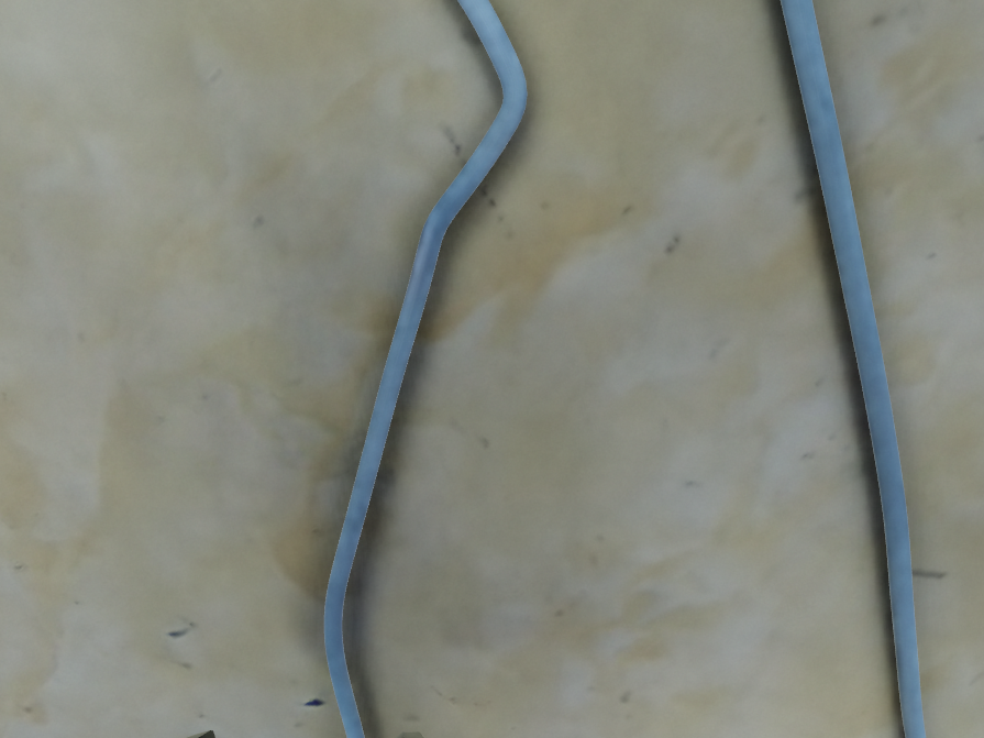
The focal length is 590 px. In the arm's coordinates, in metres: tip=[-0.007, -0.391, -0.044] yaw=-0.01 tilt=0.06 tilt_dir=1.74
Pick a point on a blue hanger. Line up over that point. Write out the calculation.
Blue hanger: at (899, 563)
Going straight down, the gripper lands at: (333, 620)
Error right in the image ≈ 0.111 m
Error up in the image ≈ 0.012 m
Image right, in the arm's axes = (cos(yaw), sin(yaw)) = (cos(-0.01), sin(-0.01)) = (1.000, -0.010)
Image up, in the arm's axes = (-sin(yaw), cos(yaw)) = (0.010, 1.000)
Move = error right · image right + error up · image up = 0.111 · (1.000, -0.010) + 0.012 · (0.010, 1.000) = (0.111, 0.011) m
Goal = tip + move = (-0.007, -0.391) + (0.111, 0.011) = (0.104, -0.380) m
Length of the move = √(0.111² + 0.011²) = 0.112 m
Already lined up (within 0.02 m)? 0.112 ≥ 0.02, so no
